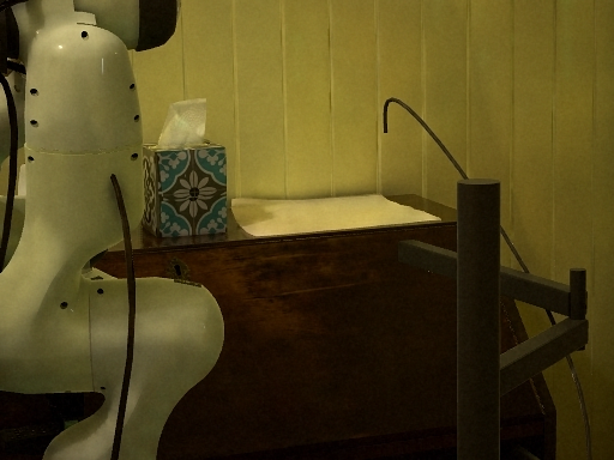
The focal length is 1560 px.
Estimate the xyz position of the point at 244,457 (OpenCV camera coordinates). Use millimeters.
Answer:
(-84, 304, 2094)

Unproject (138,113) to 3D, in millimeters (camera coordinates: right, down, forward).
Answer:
(-158, -109, 1462)

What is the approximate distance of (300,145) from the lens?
2.618 metres

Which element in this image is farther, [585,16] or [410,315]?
[585,16]

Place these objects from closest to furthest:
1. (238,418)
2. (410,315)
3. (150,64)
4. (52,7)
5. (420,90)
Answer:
(52,7) < (238,418) < (410,315) < (150,64) < (420,90)

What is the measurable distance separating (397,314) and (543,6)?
0.744 m

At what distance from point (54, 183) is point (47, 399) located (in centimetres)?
68.9

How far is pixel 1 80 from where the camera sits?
4.940ft

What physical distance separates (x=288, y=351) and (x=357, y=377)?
0.343 feet

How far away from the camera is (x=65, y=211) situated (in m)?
1.441

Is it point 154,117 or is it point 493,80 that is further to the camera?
point 493,80

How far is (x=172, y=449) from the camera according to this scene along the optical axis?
206.3 cm

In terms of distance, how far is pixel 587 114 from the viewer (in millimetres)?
2797

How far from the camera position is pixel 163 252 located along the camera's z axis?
2243 mm

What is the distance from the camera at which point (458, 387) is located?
116.9 centimetres

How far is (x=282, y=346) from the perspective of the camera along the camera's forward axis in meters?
2.197

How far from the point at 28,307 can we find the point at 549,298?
0.483 metres
